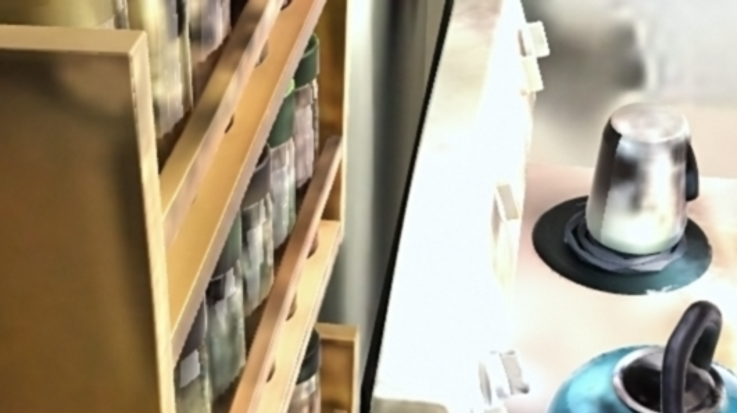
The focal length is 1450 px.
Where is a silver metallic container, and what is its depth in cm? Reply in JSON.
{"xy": [621, 201], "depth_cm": 148.6}
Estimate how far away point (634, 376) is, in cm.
114.9
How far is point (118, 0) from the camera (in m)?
0.33
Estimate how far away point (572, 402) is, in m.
1.16
